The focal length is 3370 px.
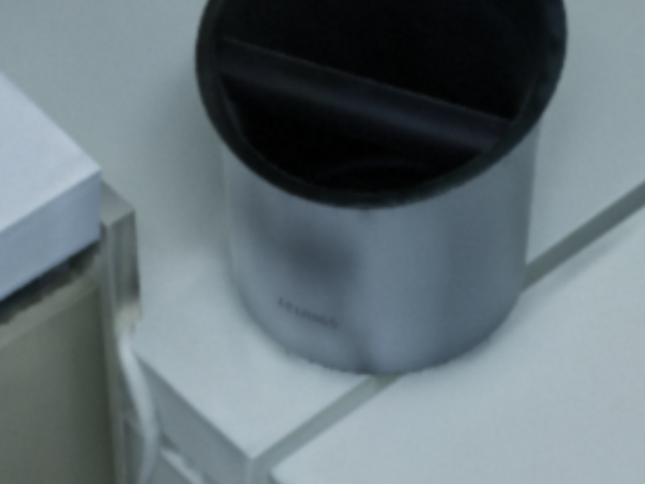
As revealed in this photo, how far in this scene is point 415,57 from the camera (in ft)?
5.455

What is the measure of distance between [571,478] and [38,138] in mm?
298

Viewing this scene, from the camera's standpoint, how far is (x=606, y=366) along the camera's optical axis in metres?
1.641

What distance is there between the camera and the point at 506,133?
5.044 feet

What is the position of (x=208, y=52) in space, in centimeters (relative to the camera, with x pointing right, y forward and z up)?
(-5.3, 157.6, 8.9)

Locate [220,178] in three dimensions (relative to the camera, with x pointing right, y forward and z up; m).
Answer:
(-0.052, 1.728, 0.033)

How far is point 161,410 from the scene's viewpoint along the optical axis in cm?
166.2

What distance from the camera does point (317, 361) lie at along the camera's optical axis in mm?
1636

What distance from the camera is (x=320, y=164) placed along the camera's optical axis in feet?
5.606

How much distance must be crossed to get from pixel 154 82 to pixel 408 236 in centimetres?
26.7

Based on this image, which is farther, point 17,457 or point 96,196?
point 17,457

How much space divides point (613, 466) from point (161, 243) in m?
0.261

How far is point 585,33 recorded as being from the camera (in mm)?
1795

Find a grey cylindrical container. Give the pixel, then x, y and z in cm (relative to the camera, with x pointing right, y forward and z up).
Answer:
[306, 292], at (-0.8, 159.9, -2.4)

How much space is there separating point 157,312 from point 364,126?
17.3 centimetres

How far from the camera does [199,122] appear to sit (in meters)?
1.755
